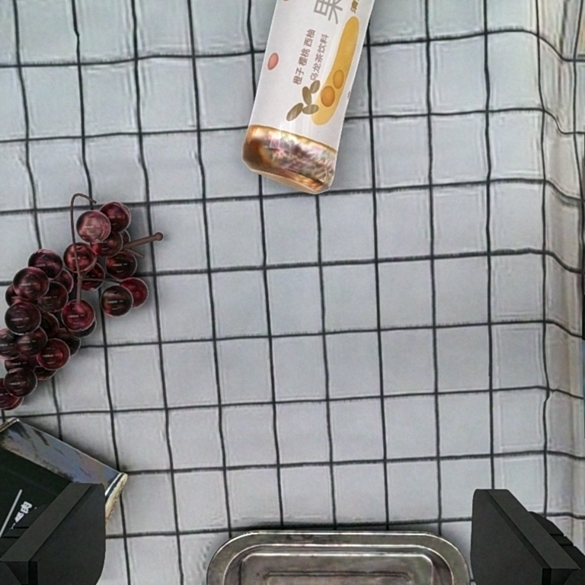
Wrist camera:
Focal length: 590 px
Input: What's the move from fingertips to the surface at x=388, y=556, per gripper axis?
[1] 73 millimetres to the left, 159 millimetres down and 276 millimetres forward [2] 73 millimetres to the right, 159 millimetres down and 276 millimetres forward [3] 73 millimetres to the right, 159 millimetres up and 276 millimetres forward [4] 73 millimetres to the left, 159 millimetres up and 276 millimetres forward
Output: 2
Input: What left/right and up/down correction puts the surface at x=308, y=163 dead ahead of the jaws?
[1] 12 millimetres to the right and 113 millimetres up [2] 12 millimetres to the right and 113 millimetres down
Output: 1
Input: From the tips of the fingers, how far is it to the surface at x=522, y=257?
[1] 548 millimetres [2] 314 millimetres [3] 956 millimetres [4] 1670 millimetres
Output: 2
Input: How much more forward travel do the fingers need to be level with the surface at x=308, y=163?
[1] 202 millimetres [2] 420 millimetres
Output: 1
